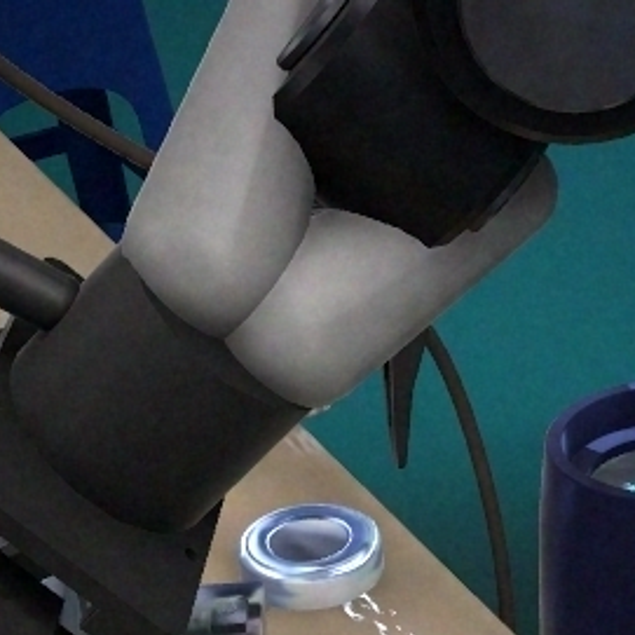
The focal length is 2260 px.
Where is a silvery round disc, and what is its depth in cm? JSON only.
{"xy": [291, 570], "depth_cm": 91.0}
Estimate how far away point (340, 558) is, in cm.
91.4
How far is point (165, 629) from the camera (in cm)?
49.1
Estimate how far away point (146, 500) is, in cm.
50.2
